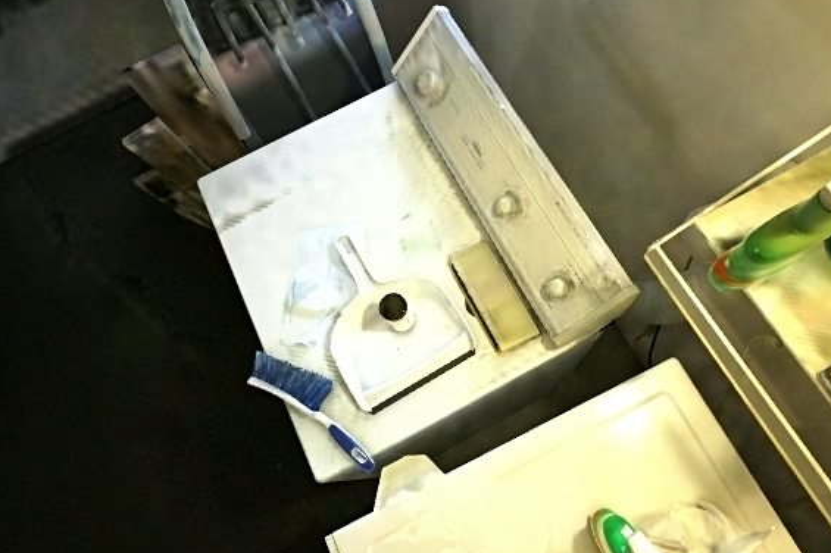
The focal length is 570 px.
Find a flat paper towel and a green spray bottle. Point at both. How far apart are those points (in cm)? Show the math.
Flat paper towel: at (497, 521), depth ~ 91.4 cm
Green spray bottle: at (793, 234), depth ~ 59.1 cm
Offset across the image ~ 52.0 cm
Depth offset = 91.4 - 59.1 = 32.3 cm
Distance = sqrt(offset across the image**2 + depth offset**2) = sqrt(52.0**2 + 32.3**2) = 61.2 cm
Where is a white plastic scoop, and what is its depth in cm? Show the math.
Pixel: (378, 378)
Edge pixels: (337, 238), (425, 384)
Apparent size = sqrt((425 - 337)**2 + (384 - 238)**2) = 170 px
Physical size ~ 33.6 cm
Depth = focal length * physical size / apparent size = 570 * 33.6 / 170 = 112.7 cm
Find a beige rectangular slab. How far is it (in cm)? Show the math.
Pixel: (506, 321)
Edge pixels: (467, 247), (520, 342)
Apparent size = sqrt((520 - 467)**2 + (342 - 247)**2) = 109 px
Physical size ~ 21.8 cm
Depth = focal length * physical size / apparent size = 570 * 21.8 / 109 = 114.0 cm
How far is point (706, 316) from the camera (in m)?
0.709
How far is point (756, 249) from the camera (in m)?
0.611
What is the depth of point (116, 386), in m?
2.136
